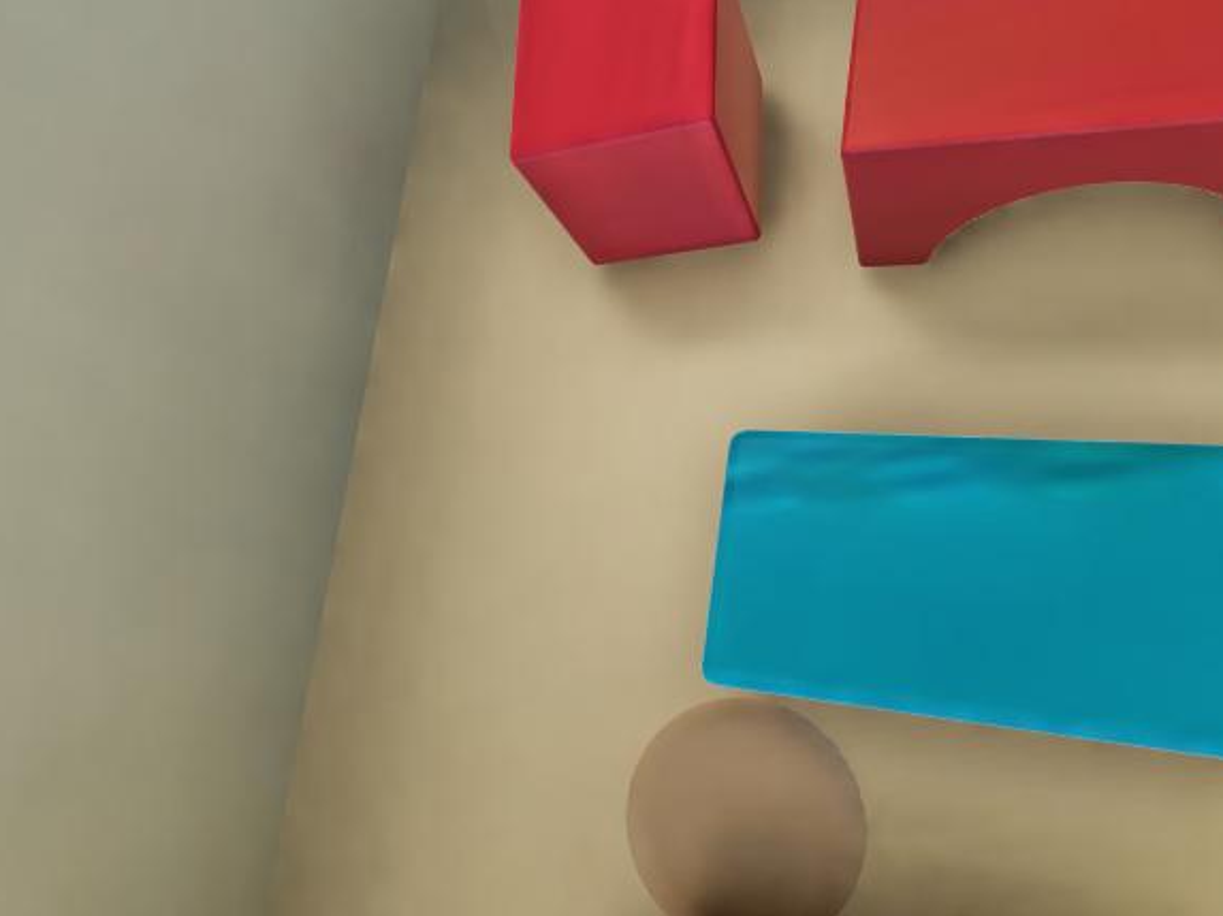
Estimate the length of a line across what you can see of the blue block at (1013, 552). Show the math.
Actual span ~ 2.9 cm
Opposite edges: (1007, 727), (1018, 437)
Span in pixels = sqrt((1018 - 1007)**2 + (727 - 437)**2) = 290 px
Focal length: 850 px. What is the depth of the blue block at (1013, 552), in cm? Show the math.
Distance from the camera = focal length * actual span / span in pixels = 850 * 2.9 / 290 = 8.5 cm
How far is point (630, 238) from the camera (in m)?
0.13
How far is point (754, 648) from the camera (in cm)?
9.2
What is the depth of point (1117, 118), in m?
0.09
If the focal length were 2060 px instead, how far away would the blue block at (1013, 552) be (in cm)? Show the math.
Distance from the camera = focal length * actual span / span in pixels = 2060 * 2.9 / 290 = 20.6 cm
